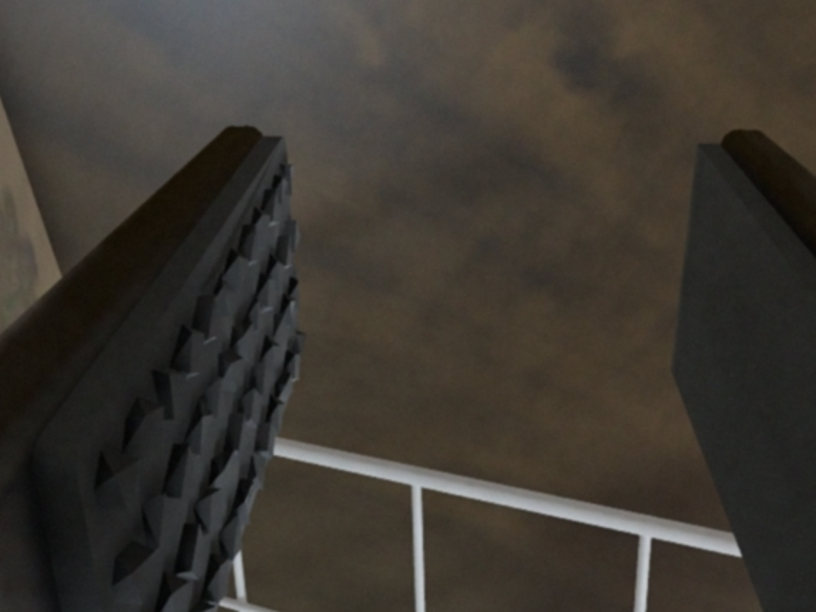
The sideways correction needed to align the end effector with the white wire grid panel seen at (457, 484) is 0.3cm left.
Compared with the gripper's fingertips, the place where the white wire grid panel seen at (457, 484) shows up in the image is lower.
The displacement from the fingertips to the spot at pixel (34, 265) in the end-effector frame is 10.7cm left, 5.6cm down and 11.5cm forward.
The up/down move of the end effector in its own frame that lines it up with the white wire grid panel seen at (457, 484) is 8.7cm down.
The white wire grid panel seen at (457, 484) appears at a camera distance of 19.4cm.
